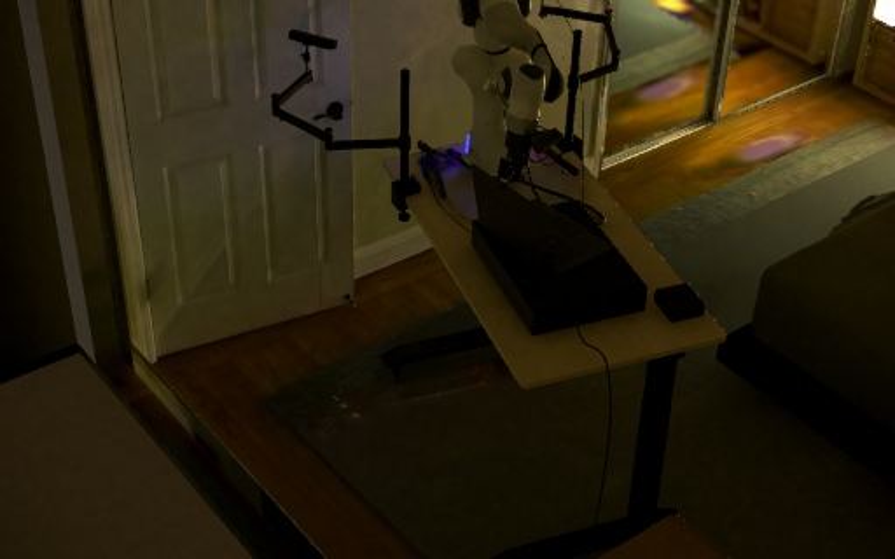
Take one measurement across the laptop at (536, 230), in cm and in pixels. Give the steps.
Actual size ≈ 39.4 cm
Opposite edges: (473, 190), (586, 263)
Apparent size = √((586 - 473)² + (263 - 190)²) = 135 px
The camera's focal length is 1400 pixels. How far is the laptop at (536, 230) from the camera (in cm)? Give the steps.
Distance from the camera = focal length · actual size / apparent size = 1400 · 39.4 / 135 = 408.6 cm
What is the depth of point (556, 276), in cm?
398.9
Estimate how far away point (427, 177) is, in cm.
457.5
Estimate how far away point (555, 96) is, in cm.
385.3
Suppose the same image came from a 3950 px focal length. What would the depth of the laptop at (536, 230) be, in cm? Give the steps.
Distance from the camera = focal length · actual size / apparent size = 3950 · 39.4 / 135 = 1152.8 cm
